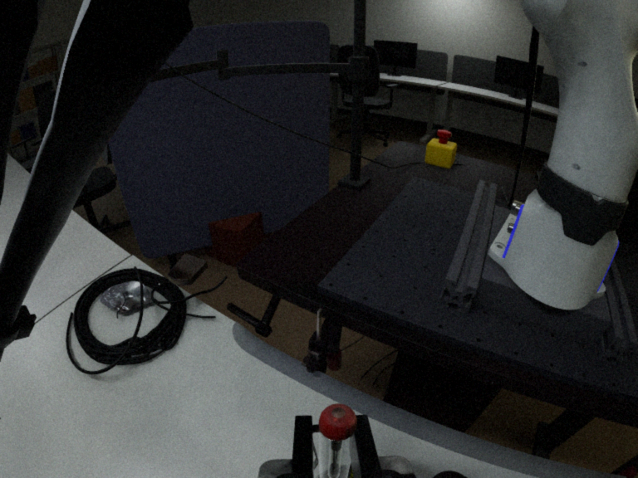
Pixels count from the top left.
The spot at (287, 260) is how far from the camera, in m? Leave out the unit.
0.482
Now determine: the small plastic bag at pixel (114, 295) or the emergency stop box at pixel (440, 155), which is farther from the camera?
emergency stop box
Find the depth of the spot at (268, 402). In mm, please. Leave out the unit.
361
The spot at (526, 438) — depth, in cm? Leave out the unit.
85.4
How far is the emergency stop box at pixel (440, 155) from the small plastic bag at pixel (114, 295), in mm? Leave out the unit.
806
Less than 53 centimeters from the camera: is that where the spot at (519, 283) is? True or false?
true
